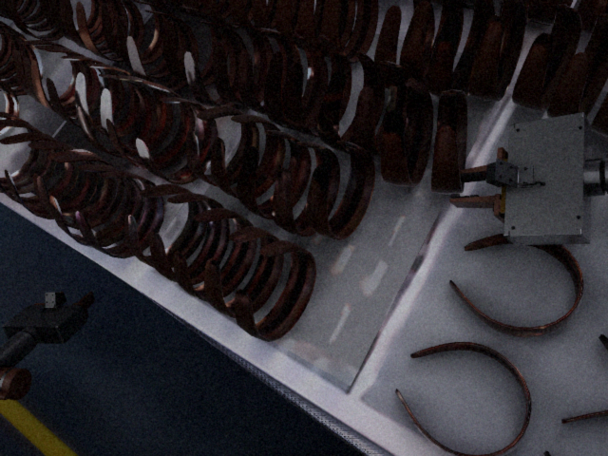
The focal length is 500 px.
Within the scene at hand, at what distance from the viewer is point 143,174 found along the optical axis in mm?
908

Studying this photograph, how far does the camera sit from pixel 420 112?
74.1 cm

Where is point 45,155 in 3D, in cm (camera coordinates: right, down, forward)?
(-50.5, -14.2, 97.4)

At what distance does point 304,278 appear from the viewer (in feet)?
2.34

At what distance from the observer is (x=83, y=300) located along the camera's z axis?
115.2 centimetres

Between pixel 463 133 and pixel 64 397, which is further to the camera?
pixel 64 397

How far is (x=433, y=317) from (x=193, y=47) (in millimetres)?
673

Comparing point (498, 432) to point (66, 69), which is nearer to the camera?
point (498, 432)

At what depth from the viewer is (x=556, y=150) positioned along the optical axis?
575mm

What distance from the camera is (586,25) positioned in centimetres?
72.5

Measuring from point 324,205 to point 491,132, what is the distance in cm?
30.4

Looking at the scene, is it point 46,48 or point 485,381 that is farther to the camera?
point 46,48

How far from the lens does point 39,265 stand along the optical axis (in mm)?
1850

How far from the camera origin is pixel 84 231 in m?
0.73

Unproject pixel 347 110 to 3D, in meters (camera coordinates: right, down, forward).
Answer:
(0.073, -0.198, 0.844)

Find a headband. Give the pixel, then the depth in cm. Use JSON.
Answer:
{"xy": [455, 123], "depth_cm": 72.6}

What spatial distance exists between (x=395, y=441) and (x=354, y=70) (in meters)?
0.60

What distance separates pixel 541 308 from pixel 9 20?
1347 millimetres
